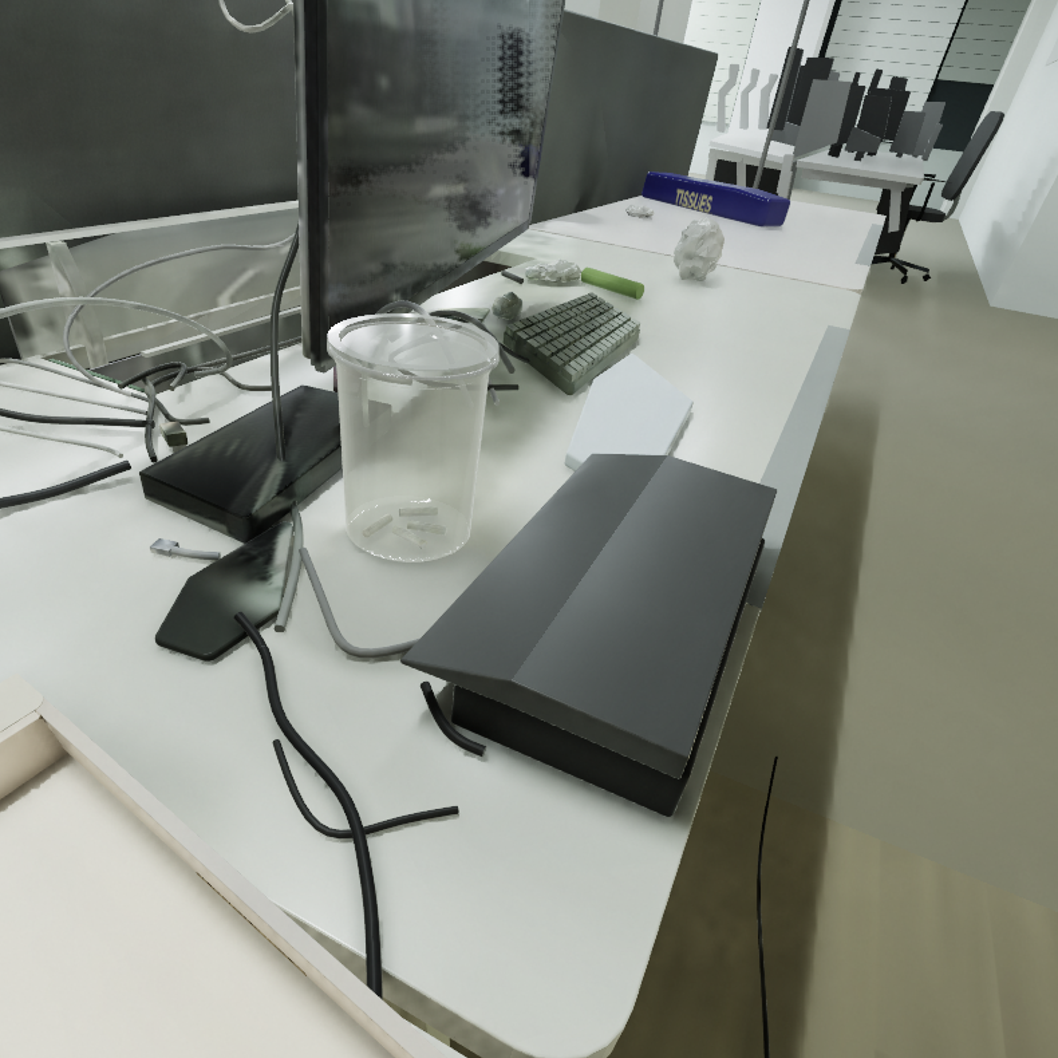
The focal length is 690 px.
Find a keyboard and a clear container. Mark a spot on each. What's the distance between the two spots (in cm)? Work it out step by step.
Keyboard: at (556, 352), depth ~ 83.2 cm
Clear container: at (431, 451), depth ~ 43.4 cm
Offset across the image ~ 25.0 cm
Depth offset = 83.2 - 43.4 = 39.8 cm
Total distance = sqrt(offset across the image**2 + depth offset**2) = sqrt(25.0**2 + 39.8**2) = 47.0 cm
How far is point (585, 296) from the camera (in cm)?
105.3
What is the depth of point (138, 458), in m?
0.575
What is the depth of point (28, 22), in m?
0.632
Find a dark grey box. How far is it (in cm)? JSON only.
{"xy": [571, 614], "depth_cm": 37.1}
